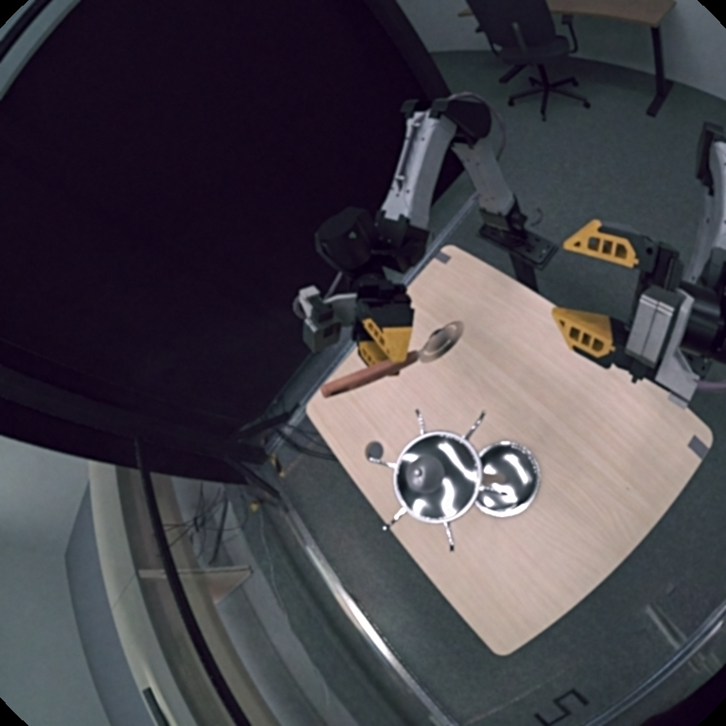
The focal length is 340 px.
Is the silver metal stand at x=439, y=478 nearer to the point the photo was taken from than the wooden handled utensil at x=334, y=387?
Yes.
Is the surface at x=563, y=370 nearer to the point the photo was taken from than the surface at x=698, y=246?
No.
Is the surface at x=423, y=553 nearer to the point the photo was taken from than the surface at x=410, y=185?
No.
